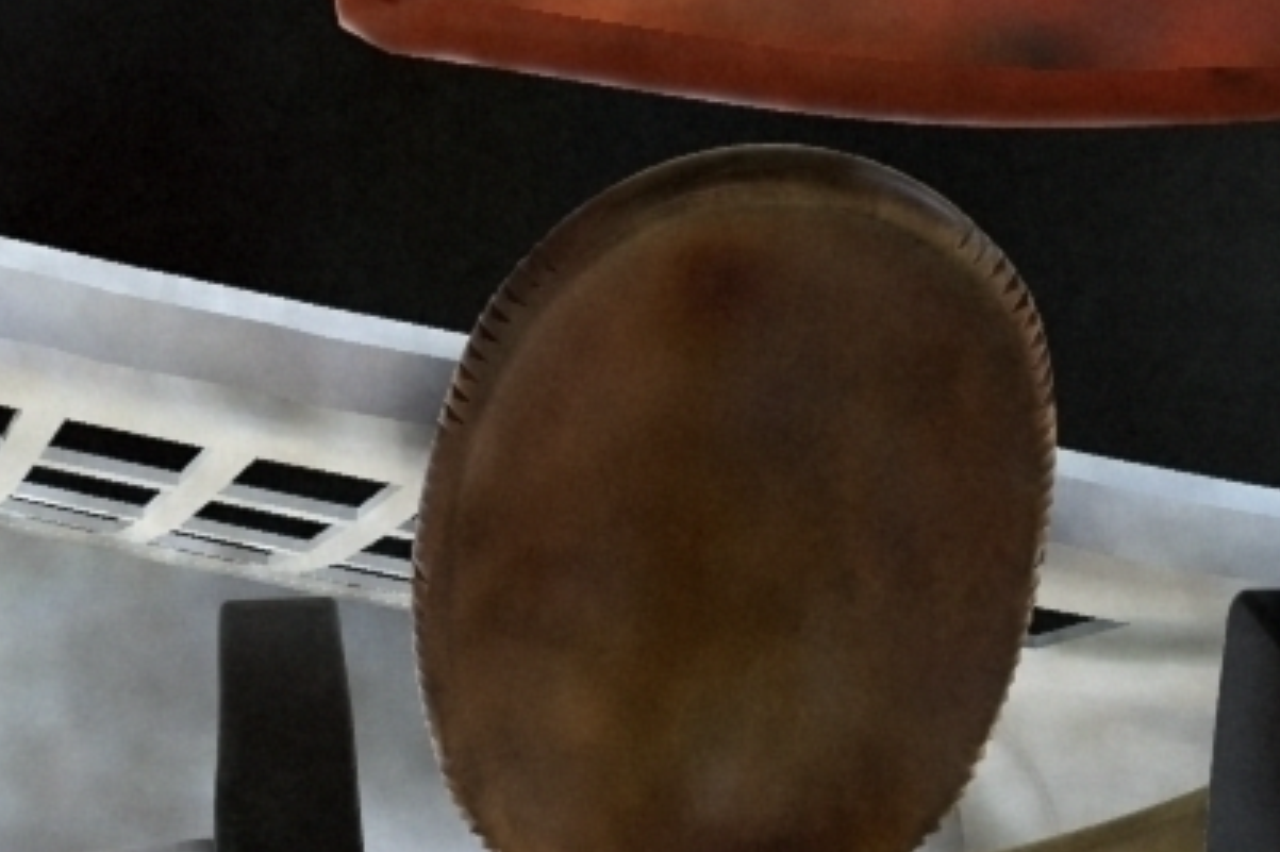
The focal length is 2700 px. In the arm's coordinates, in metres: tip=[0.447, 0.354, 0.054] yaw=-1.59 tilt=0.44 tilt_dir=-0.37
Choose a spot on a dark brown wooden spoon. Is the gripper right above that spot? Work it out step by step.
Dark brown wooden spoon: at (649, 681)
Spot straight below the gripper: (684, 703)
Offset right in the image ≈ -0.002 m
Offset up in the image ≈ 0.002 m
Image right, in the arm's axes = (cos(yaw), sin(yaw)) = (cos(-1.59), sin(-1.59)) = (-0.019, -1.000)
Image up, in the arm's axes = (-sin(yaw), cos(yaw)) = (1.000, -0.019)
Move = offset right × image right + offset up × image up = -0.002 × (-0.019, -1.000) + 0.002 × (1.000, -0.019) = (0.002, 0.002) m
Goal = tip + move = (0.447, 0.354) + (0.002, 0.002) = (0.449, 0.356) m
Distance to move = √(0.002² + 0.002²) = 0.003 m
Lined up (within 0.02 m)? 0.003 < 0.02, so yes
